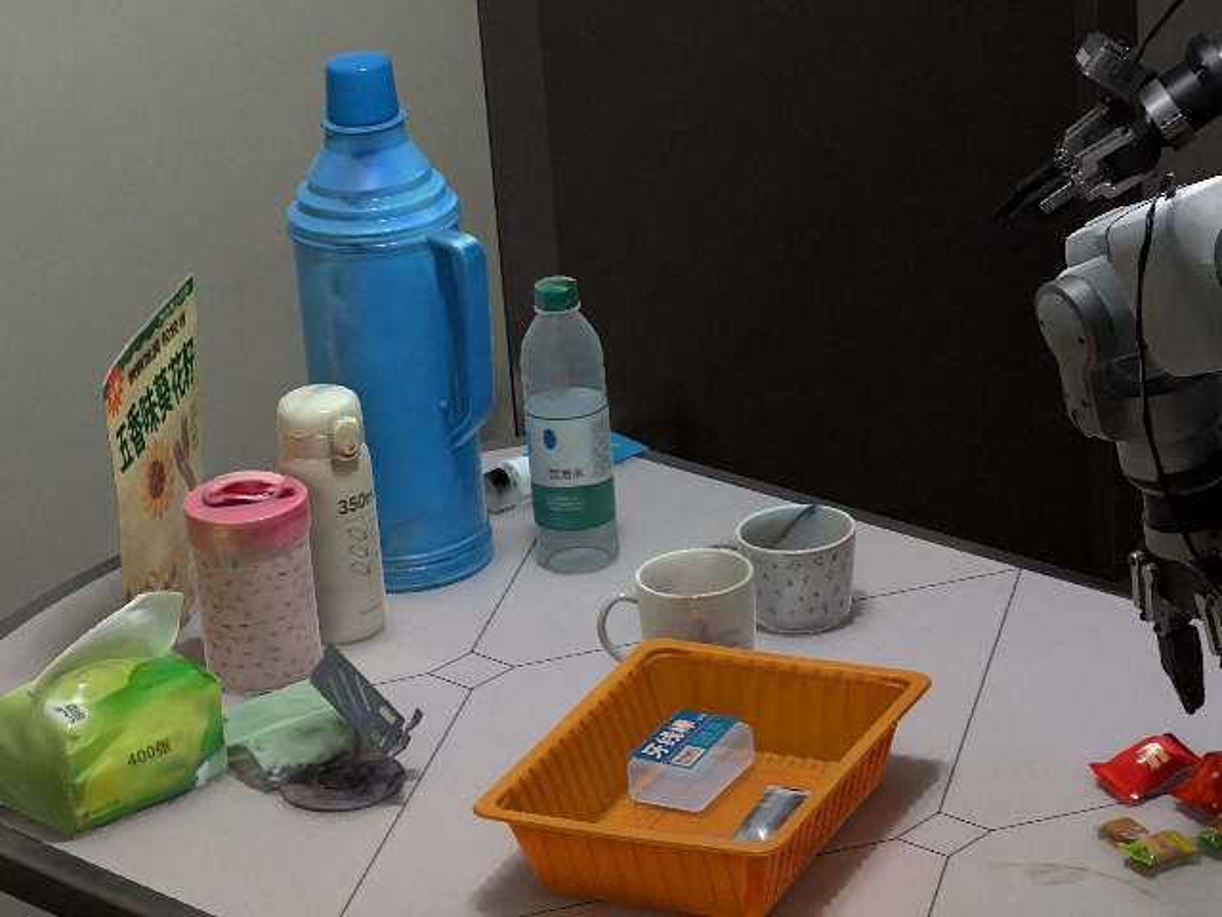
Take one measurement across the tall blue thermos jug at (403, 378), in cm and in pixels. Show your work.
Real size ≈ 34.0 cm
Opposite edges: (370, 126), (432, 589)
Size in pixels = √((432 − 370)² + (589 − 126)²) = 467 px
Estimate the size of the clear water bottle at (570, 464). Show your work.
Real size ≈ 19.6 cm
Opposite edges: (557, 311), (580, 575)
Size in pixels = √((580 − 557)² + (575 − 311)²) = 265 px
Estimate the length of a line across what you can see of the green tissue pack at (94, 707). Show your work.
Real size ≈ 11.6 cm
Opposite edges: (69, 648), (140, 811)
Size in pixels = √((140 − 69)² + (811 − 648)²) = 178 px
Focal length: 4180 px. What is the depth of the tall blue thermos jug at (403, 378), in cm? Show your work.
Distance = focal length × real size ÷ size in pixels = 4180 × 34.0 ÷ 467 = 304.3 cm
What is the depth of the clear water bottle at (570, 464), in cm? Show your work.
Distance = focal length × real size ÷ size in pixels = 4180 × 19.6 ÷ 265 = 309.2 cm
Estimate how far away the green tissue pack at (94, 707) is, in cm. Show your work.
Distance = focal length × real size ÷ size in pixels = 4180 × 11.6 ÷ 178 = 272.4 cm
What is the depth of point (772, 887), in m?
2.514
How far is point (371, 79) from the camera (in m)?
2.898
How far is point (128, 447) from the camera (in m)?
2.854
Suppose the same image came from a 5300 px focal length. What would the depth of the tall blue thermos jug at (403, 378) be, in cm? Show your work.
Distance = focal length × real size ÷ size in pixels = 5300 × 34.0 ÷ 467 = 385.9 cm
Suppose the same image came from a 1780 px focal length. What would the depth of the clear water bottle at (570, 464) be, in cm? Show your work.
Distance = focal length × real size ÷ size in pixels = 1780 × 19.6 ÷ 265 = 131.7 cm
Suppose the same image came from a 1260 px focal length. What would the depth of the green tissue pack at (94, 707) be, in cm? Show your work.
Distance = focal length × real size ÷ size in pixels = 1260 × 11.6 ÷ 178 = 82.1 cm
